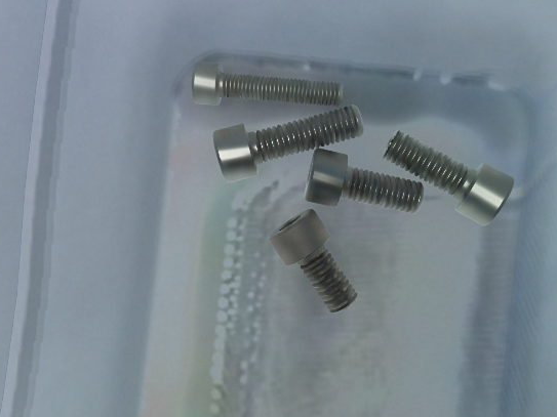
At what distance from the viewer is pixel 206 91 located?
0.386 ft

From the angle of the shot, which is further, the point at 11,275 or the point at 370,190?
the point at 11,275

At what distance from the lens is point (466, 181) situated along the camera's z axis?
111 millimetres

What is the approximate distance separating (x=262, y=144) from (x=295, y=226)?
21mm

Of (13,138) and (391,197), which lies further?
(13,138)

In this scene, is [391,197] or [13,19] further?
[13,19]

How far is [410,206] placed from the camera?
0.375 ft

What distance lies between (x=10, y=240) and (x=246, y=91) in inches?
2.98

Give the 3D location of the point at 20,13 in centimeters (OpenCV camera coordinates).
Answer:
(-7.0, -5.3, 13.5)

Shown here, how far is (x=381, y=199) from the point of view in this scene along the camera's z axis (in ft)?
0.38

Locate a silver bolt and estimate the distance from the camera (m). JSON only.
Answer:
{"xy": [472, 198], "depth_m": 0.108}

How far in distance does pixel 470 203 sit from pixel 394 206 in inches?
0.66

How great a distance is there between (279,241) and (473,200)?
0.04m

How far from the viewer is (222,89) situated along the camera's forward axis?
11.9 cm

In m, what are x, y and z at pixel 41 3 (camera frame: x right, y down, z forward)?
(-0.064, -0.055, 0.135)

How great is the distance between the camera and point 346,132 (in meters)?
0.12

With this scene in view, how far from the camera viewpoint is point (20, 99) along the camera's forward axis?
0.445 ft

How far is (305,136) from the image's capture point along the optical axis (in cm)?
11.5

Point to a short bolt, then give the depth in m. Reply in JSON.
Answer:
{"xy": [348, 184], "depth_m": 0.114}
